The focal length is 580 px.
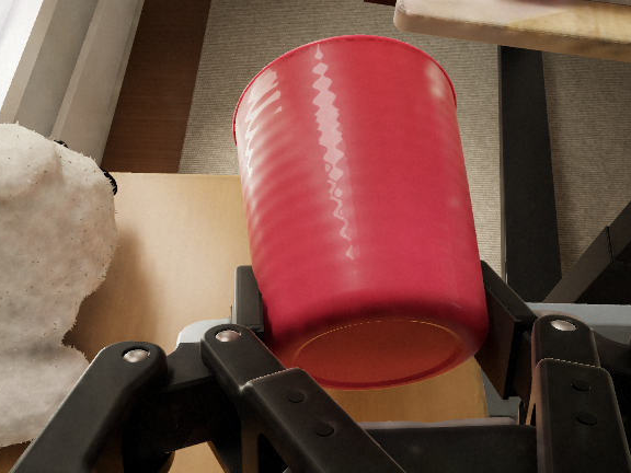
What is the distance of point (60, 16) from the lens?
1.086 metres

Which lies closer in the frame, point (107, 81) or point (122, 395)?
point (122, 395)

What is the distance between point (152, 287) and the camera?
0.763 ft

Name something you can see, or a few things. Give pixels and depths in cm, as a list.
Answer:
- red cup [405, 237]: 13.4 cm

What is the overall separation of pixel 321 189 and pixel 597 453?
80mm

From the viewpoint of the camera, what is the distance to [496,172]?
1.285m

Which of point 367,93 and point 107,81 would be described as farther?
point 107,81

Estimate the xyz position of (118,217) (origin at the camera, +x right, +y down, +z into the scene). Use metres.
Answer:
(-0.086, -0.008, 0.251)

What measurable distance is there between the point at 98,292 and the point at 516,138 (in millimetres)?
1108

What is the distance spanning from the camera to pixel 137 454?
11.5 cm

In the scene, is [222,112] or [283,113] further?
[222,112]

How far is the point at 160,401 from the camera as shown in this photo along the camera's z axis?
11.3 centimetres

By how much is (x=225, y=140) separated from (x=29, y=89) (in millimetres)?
446

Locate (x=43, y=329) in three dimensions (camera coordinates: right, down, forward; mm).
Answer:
(-89, 30, 186)

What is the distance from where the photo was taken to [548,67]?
1.472m

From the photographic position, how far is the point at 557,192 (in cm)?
126.2

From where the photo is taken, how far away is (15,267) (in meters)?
0.173

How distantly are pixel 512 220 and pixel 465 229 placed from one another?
97.8 cm
